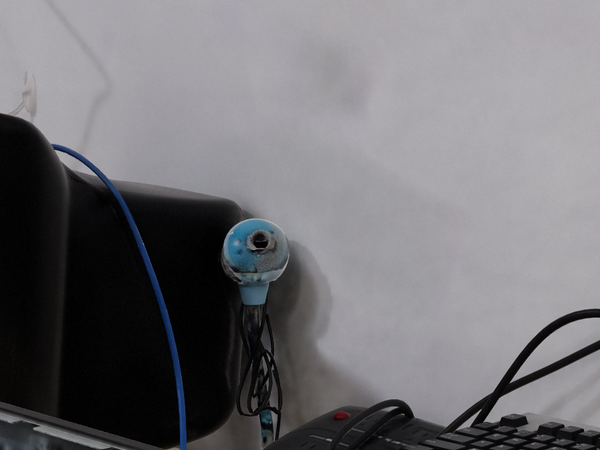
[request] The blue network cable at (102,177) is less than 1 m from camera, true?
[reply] no
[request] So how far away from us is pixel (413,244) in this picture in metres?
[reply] approximately 1.94 m
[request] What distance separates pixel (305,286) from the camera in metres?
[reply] approximately 2.06 m
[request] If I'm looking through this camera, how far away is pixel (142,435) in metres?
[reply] approximately 2.02 m
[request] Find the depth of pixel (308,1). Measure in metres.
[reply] approximately 2.01 m
